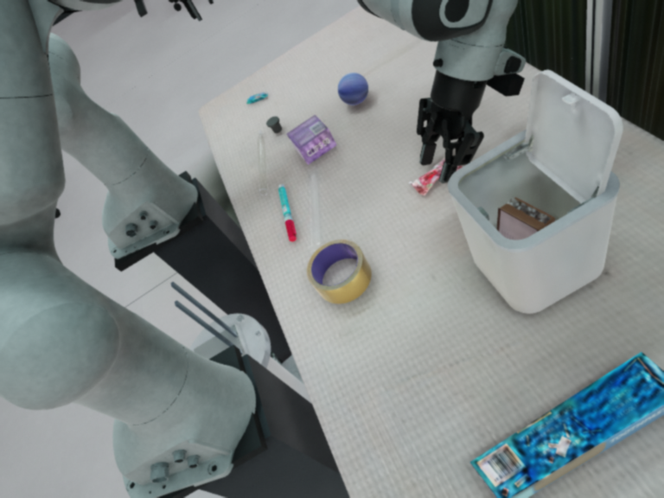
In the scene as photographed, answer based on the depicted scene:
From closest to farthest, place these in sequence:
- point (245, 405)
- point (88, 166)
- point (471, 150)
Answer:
1. point (245, 405)
2. point (471, 150)
3. point (88, 166)

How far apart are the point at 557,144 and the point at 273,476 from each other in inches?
24.70

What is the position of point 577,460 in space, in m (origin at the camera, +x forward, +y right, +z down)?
(0.471, 0.243, 0.210)

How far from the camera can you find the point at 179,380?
0.56 meters

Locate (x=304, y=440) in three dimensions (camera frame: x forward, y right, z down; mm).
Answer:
(772, -44, 312)

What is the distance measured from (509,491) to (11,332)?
460mm

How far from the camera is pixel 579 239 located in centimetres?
50.9

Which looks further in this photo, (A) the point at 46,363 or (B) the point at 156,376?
(B) the point at 156,376

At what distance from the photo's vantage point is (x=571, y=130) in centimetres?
48.9

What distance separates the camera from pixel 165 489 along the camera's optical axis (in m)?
0.64

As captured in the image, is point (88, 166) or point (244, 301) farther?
point (244, 301)

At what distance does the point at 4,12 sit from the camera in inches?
13.24

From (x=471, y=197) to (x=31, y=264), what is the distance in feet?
1.60

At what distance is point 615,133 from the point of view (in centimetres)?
42.6

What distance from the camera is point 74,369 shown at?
36.9 cm

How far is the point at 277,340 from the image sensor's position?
4.493 ft

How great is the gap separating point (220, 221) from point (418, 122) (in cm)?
50.5
